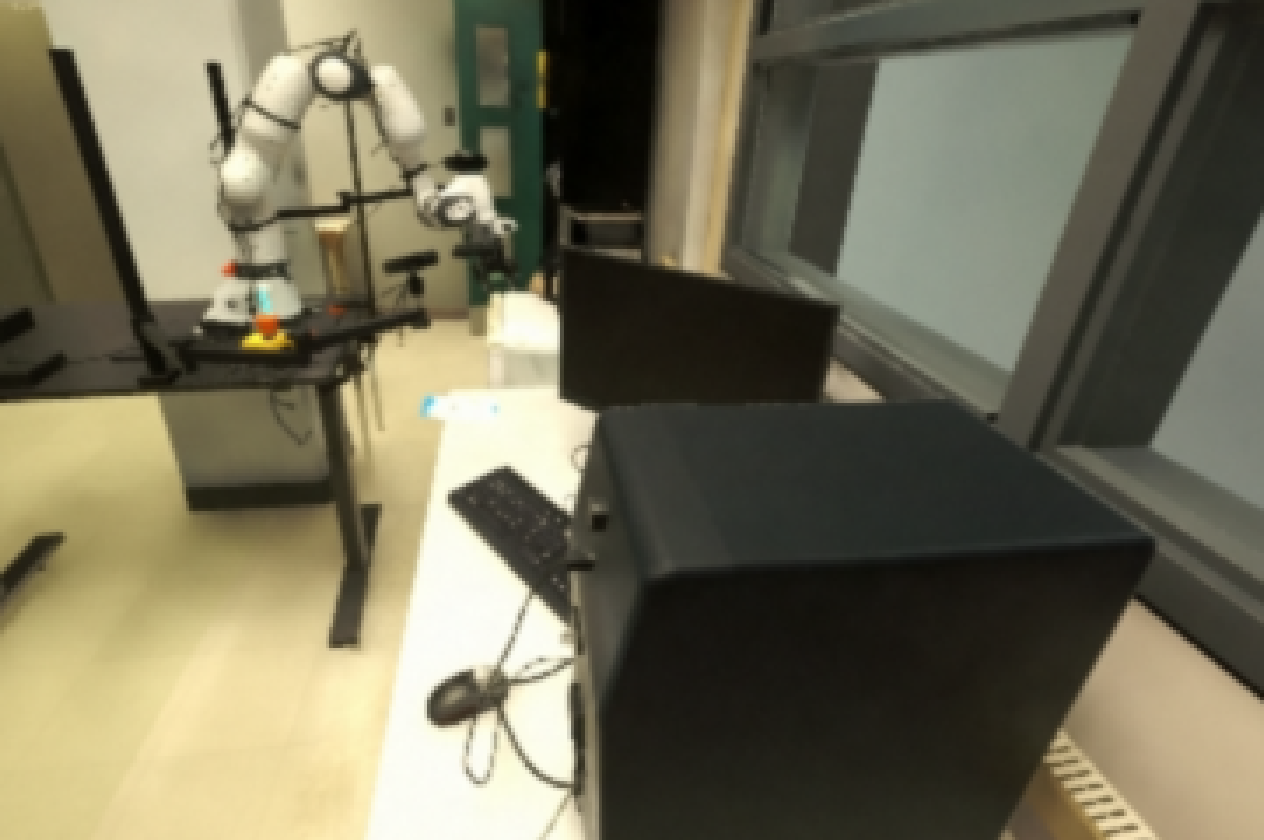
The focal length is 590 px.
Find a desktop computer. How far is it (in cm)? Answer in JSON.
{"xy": [961, 614], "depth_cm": 46.9}
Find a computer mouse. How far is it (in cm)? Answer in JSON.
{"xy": [442, 712], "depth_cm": 79.2}
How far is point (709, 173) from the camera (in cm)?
165.2
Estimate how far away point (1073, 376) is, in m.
0.67
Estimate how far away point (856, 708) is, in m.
0.50
